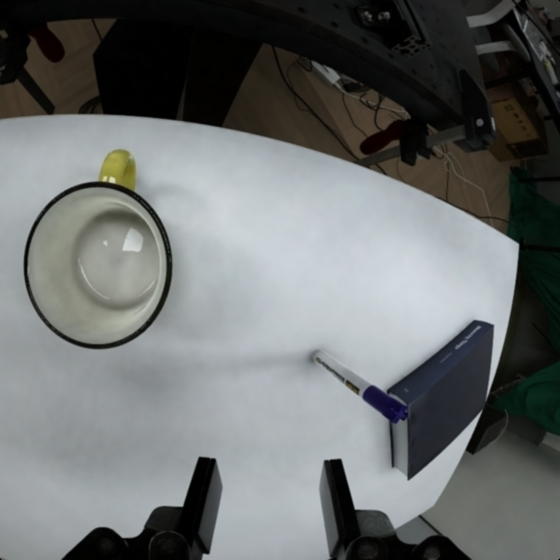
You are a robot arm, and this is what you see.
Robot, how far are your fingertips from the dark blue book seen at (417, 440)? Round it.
0.36 m

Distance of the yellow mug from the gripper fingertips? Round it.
0.21 m

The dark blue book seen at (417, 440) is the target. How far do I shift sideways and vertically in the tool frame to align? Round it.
0.21 m to the right and 0.21 m down

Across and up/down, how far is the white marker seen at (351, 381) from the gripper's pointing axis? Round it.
0.07 m to the right and 0.03 m down

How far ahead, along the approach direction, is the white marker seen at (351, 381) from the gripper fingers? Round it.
0.12 m

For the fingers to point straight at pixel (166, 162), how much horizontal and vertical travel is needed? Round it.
0.10 m to the left and 0.15 m up

